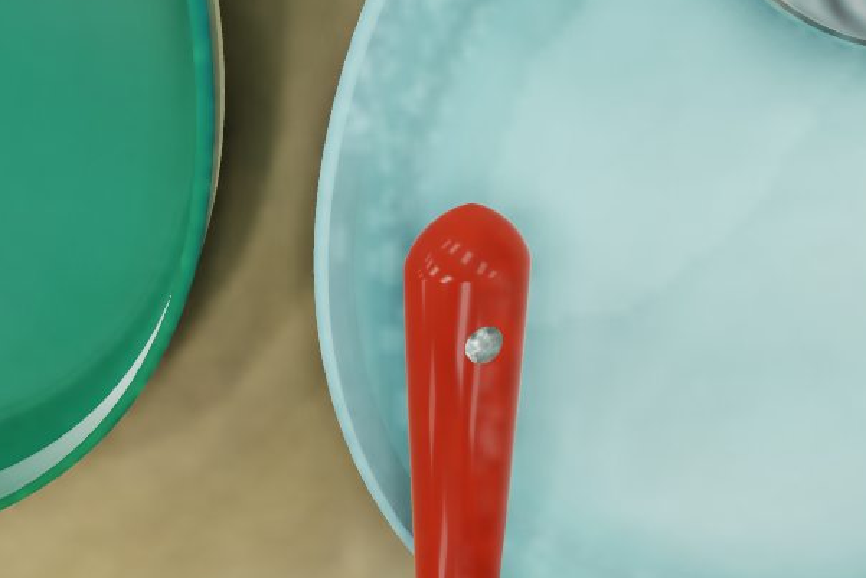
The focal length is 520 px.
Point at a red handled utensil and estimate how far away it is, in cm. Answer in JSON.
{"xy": [466, 317], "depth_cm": 6.4}
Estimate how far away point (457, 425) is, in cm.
6.9
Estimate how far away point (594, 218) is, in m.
0.087
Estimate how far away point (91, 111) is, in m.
0.081
